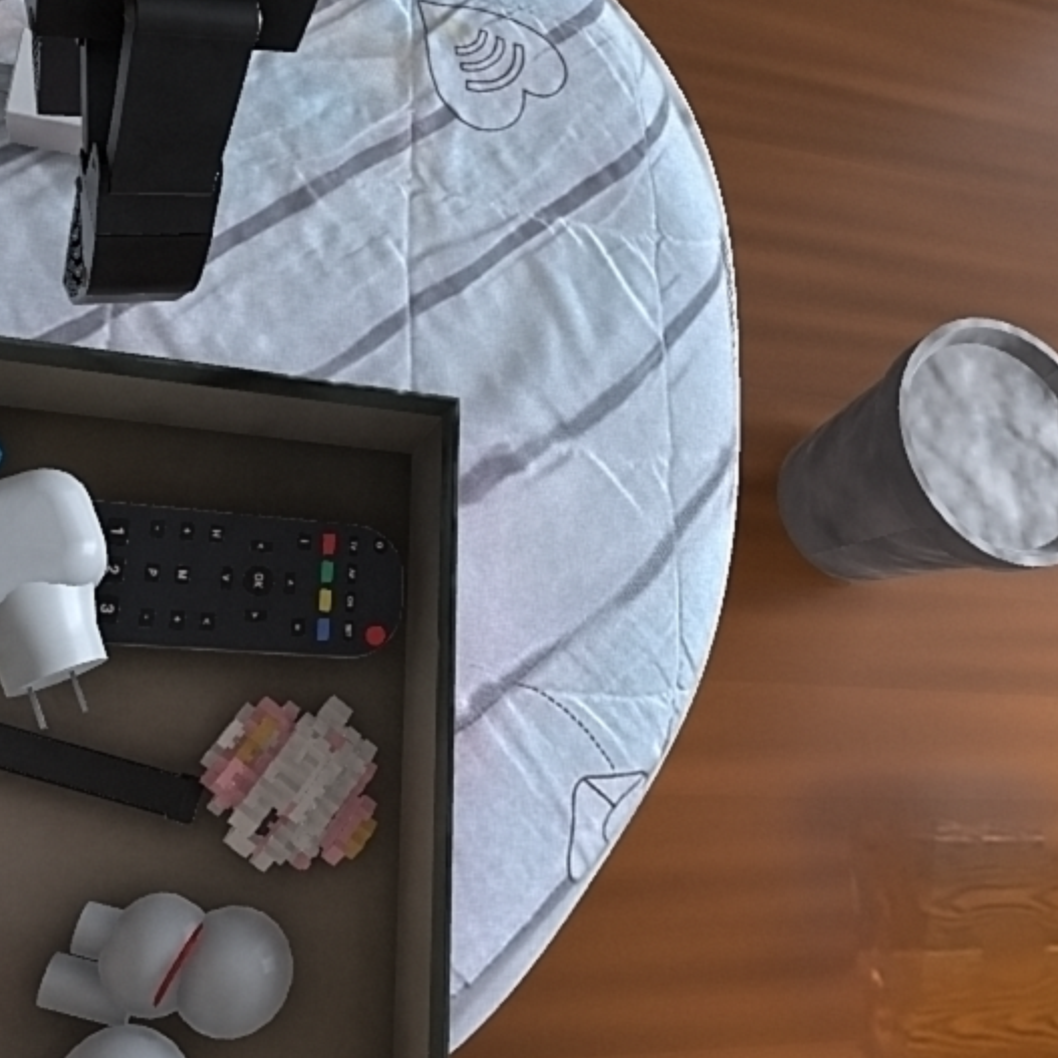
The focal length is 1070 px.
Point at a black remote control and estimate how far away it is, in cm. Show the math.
Location: (217, 569)
Edge pixels: (241, 652), (249, 513)
Size in the image = √((249 - 241)² + (652 - 513)²) = 139 px
Real size ≈ 4.6 cm
Distance from the camera = focal length × real size / size in the image = 1070 × 4.6 / 139 = 35.4 cm
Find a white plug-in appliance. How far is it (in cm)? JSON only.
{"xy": [41, 522], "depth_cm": 30.4}
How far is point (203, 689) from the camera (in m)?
0.356
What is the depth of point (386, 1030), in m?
0.342
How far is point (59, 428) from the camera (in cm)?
36.7
